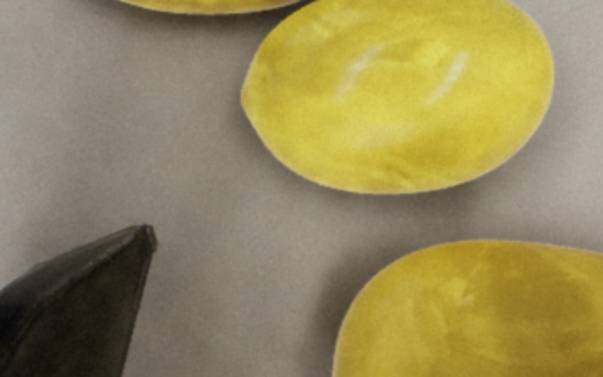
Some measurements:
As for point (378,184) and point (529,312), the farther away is point (378,184).
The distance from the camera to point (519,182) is 15.0 cm.
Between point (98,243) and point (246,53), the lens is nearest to point (98,243).
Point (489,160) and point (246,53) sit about 7.9 cm from each other.
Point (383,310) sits 11.1 cm from the camera.
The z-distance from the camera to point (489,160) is 12.1 cm.
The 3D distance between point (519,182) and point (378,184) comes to 5.1 cm.
